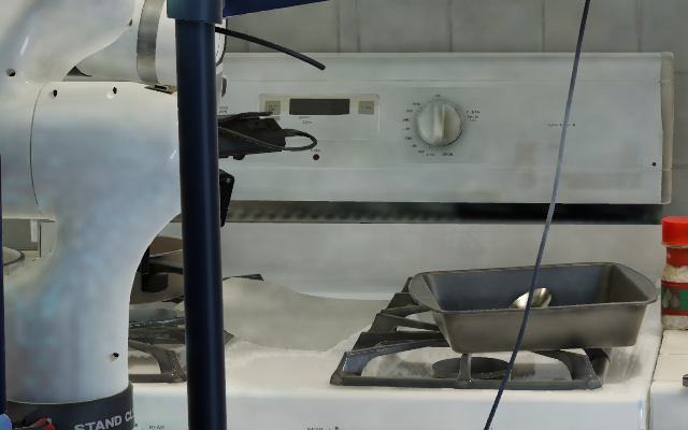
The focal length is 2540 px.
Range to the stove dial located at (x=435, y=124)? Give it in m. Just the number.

2.89

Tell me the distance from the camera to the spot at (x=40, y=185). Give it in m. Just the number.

1.97

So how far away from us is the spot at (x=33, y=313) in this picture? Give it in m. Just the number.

1.99

